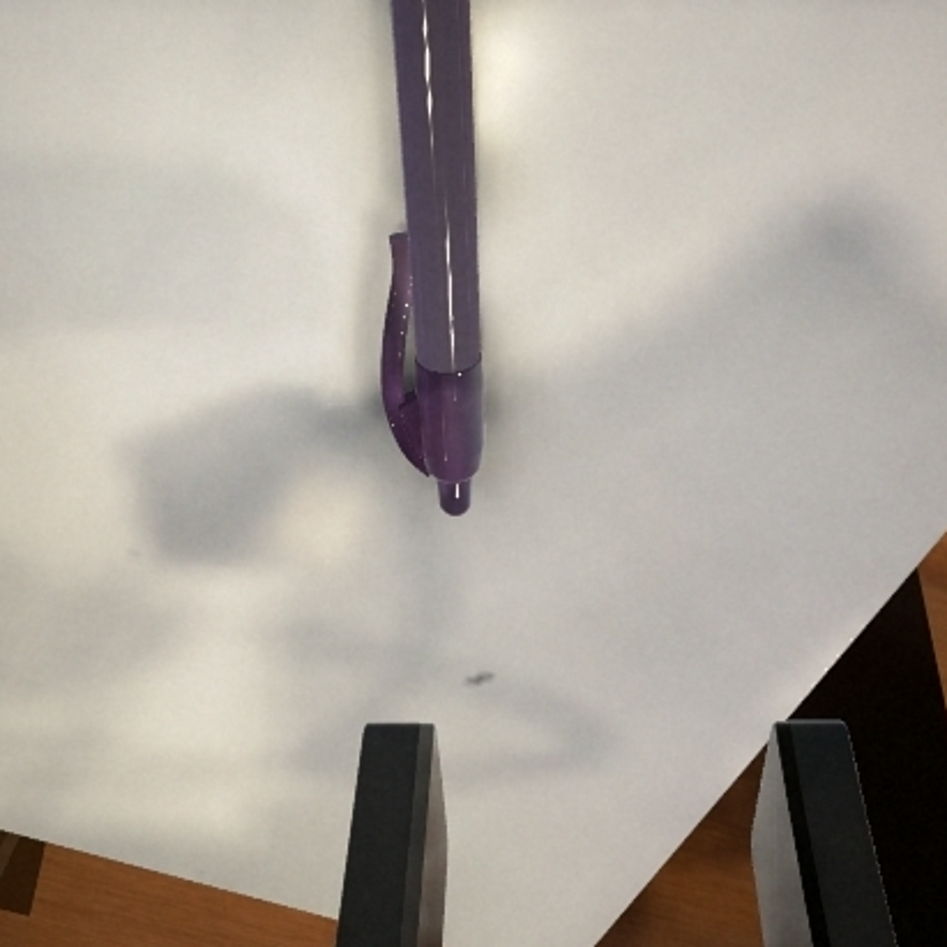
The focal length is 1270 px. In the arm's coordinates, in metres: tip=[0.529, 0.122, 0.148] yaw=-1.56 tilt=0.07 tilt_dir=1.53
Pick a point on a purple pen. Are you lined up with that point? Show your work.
Purple pen: at (436, 406)
Going straight down, the gripper lands at: (626, 287)
Gap right in the image ≈ -0.029 m
Gap up in the image ≈ -0.016 m
Image right, in the arm's axes = (cos(yaw), sin(yaw)) = (cos(-1.56), sin(-1.56)) = (0.011, -1.000)
Image up, in the arm's axes = (-sin(yaw), cos(yaw)) = (1.000, 0.011)
Move = gap right × image right + gap up × image up = -0.029 × (0.011, -1.000) + (-0.016) × (1.000, 0.011) = (-0.016, 0.029) m
Goal = tip + move = (0.529, 0.122) + (-0.016, 0.029) = (0.513, 0.151) m
Length of the move = √((-0.016)² + 0.029²) = 0.033 m
Lined up (within 0.02 m)? 0.033 ≥ 0.02, so no
